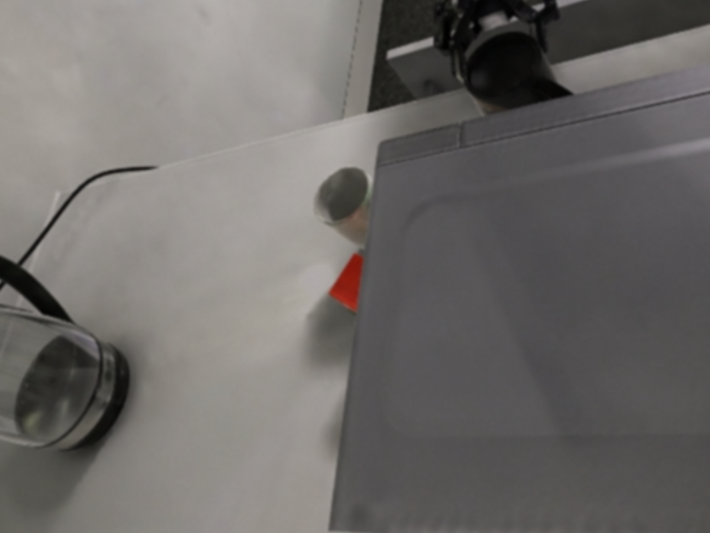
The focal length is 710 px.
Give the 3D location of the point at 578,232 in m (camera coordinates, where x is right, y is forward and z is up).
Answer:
(0.135, 0.422, 0.020)

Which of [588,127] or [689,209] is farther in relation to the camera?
[588,127]

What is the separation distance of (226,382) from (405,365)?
0.467m

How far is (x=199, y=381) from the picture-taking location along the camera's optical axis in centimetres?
89.2

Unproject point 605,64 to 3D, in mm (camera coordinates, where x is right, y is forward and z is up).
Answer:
(281, 776, 226)

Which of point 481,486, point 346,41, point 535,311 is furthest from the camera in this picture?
point 346,41

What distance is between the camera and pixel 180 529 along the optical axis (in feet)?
2.656

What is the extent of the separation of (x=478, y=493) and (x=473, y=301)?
11.5cm

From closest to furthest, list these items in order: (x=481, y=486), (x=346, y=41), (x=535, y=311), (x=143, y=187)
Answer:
(x=481, y=486) < (x=535, y=311) < (x=143, y=187) < (x=346, y=41)

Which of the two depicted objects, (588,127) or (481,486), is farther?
(588,127)

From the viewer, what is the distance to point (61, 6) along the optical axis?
1.312 metres

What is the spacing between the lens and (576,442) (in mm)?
372

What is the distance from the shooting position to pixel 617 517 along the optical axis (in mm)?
347

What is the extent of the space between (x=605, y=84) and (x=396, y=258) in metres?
0.420

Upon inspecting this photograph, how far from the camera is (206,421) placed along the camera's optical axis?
858mm

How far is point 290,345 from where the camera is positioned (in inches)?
33.10

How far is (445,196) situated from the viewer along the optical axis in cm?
48.7

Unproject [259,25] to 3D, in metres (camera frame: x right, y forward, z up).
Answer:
(-0.249, 1.844, 0.633)

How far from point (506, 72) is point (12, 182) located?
0.860 meters

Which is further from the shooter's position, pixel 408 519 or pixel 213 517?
pixel 213 517

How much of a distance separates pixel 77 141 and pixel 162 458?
2.278 ft

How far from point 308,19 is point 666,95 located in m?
1.771

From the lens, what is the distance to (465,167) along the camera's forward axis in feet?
1.605
